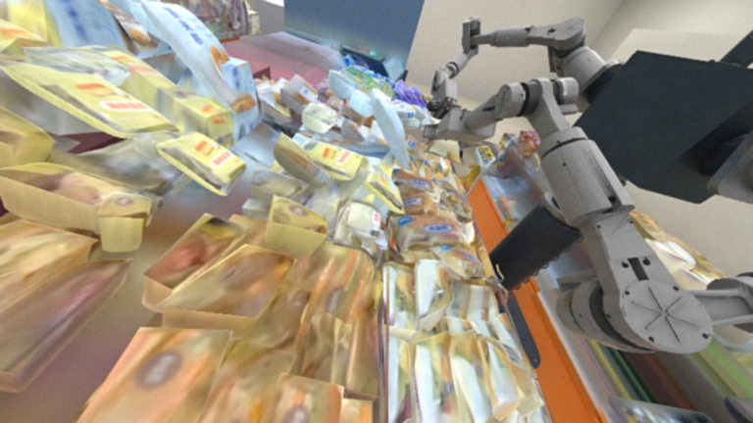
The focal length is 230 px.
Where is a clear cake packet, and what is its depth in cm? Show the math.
Position in the image: (422, 226)
Edge pixels: (393, 235), (462, 231)
Size in pixels = √((462 − 393)² + (235 − 231)²) = 69 px
Physical size ≈ 14.9 cm
Distance from the camera = focal length × physical size ÷ size in pixels = 230 × 14.9 ÷ 69 = 49.7 cm
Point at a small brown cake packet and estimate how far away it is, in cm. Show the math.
Position in the image: (326, 327)
Edge pixels: (307, 343), (347, 351)
Size in pixels = √((347 − 307)² + (351 − 343)²) = 41 px
Physical size ≈ 4.7 cm
Distance from the camera = focal length × physical size ÷ size in pixels = 230 × 4.7 ÷ 41 = 26.4 cm
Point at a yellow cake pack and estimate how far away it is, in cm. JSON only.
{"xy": [336, 163], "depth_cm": 37.3}
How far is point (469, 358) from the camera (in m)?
0.32
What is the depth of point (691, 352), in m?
0.18
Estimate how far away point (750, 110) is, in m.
0.37
